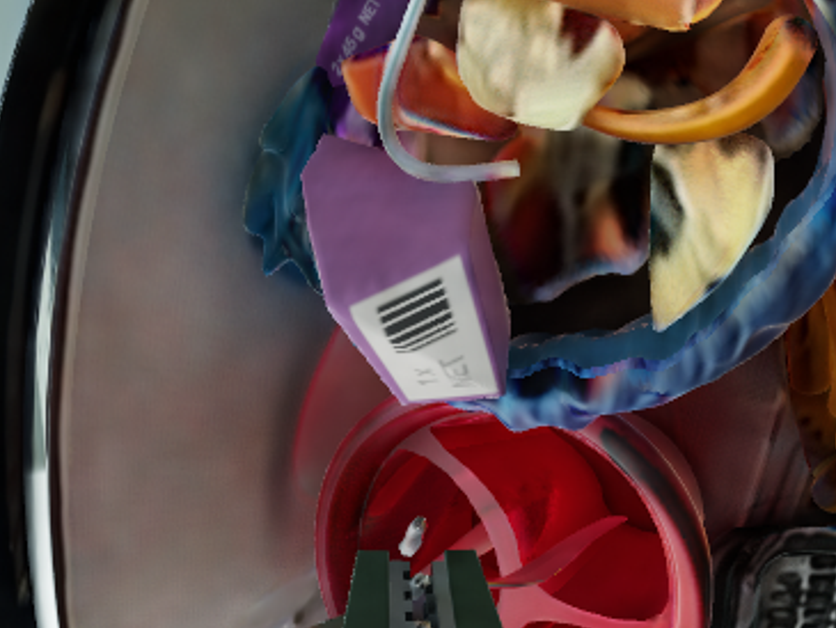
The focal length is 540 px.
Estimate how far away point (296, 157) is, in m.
0.185
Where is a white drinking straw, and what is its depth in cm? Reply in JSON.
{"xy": [390, 138], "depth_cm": 13.6}
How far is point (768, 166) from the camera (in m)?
0.094
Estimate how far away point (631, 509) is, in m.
0.243
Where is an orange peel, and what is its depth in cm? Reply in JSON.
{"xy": [775, 83], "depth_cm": 7.7}
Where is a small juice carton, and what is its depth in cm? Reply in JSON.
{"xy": [420, 292], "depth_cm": 11.4}
